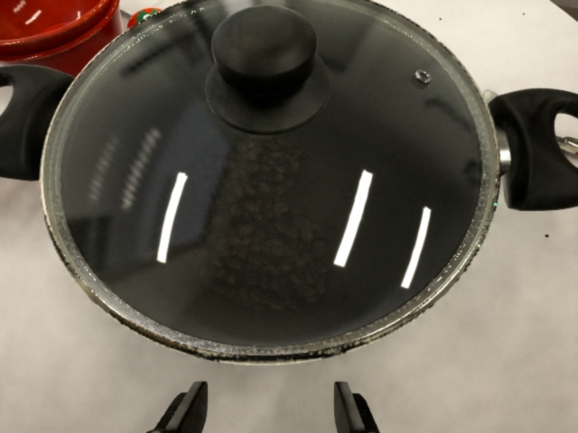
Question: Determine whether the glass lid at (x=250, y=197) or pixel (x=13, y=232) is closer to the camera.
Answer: glass lid at (x=250, y=197)

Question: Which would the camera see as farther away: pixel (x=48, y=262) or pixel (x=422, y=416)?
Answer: pixel (x=48, y=262)

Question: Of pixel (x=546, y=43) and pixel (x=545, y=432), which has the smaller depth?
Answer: pixel (x=545, y=432)

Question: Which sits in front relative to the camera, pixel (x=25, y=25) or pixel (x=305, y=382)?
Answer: pixel (x=305, y=382)

